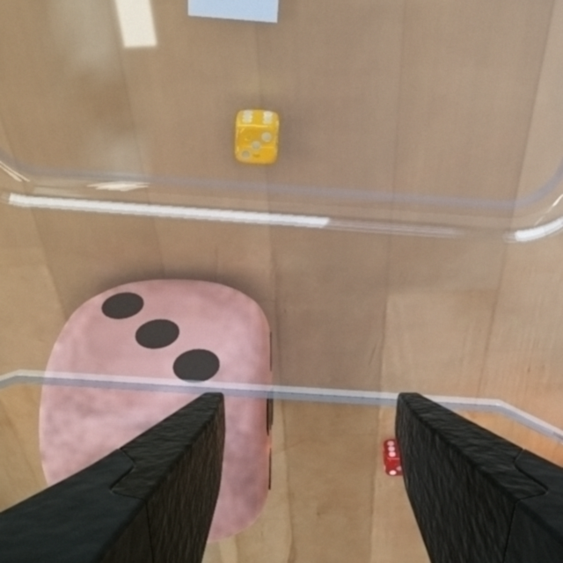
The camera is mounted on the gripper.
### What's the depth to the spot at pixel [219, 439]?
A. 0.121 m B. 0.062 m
A

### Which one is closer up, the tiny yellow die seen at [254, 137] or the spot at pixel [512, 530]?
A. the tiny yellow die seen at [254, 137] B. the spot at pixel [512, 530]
B

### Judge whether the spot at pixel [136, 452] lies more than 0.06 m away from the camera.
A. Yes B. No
A

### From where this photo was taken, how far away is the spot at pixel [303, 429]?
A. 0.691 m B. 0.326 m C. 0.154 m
B

